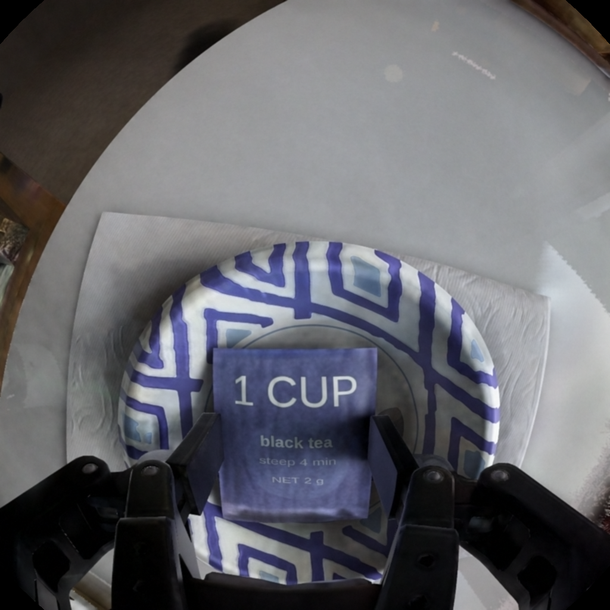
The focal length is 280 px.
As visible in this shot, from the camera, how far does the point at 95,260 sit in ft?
0.411

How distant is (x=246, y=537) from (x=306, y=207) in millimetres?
160

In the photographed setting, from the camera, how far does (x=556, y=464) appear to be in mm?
112

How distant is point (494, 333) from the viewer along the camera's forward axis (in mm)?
119

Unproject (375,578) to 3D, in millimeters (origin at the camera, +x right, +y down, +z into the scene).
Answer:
(30, 115, 73)

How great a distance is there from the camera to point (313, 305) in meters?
0.108

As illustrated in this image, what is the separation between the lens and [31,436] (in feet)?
0.383

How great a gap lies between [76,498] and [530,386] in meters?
0.199

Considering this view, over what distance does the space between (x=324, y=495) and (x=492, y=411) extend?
7.4 centimetres

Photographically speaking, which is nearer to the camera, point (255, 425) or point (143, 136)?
point (255, 425)

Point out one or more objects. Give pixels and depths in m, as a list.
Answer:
- blue packet (306, 452): 0.096 m

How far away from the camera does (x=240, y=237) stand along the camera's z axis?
0.128m

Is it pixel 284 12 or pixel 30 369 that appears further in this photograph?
pixel 284 12

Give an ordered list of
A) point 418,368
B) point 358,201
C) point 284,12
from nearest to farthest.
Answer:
point 418,368 < point 358,201 < point 284,12

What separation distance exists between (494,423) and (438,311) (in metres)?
0.051

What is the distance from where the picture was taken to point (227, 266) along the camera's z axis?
90 mm

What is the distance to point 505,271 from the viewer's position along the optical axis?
12.7 cm

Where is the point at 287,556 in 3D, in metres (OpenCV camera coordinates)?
(-0.008, 0.112, 0.087)
